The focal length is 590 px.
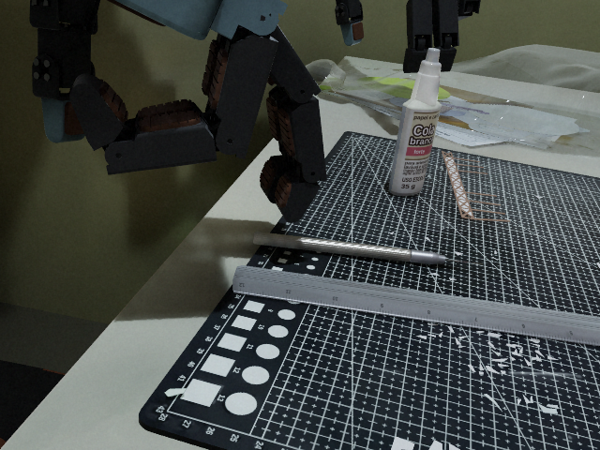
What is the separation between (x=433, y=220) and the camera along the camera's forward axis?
1.439 feet

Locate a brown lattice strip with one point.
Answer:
[454,177]

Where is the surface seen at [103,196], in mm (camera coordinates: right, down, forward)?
(-441, -64, 1317)

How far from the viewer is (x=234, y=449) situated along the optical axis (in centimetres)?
22.2

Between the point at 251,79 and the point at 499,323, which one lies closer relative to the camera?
the point at 251,79

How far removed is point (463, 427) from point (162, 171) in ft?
3.610

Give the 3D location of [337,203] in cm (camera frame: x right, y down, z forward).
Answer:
(2.8, -1.6, 44.6)

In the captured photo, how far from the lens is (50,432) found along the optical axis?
22.3 centimetres

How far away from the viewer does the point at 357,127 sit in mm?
658

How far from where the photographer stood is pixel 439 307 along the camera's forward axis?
320 mm

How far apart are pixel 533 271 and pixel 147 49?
3.204ft

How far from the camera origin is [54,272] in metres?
1.429

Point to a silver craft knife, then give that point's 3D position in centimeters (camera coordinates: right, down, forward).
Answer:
[386,251], at (5.4, 1.7, 36.7)

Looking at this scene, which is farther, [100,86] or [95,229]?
[95,229]

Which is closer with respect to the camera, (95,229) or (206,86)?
(206,86)

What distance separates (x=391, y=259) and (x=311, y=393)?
0.447 feet

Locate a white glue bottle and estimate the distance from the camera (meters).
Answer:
(412, 176), 0.464 meters

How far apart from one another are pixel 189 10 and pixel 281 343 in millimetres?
155

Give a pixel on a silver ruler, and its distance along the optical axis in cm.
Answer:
[578,324], 32.0 cm

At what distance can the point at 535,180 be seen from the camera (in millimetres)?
551

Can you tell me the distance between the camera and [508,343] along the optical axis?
1.003 feet
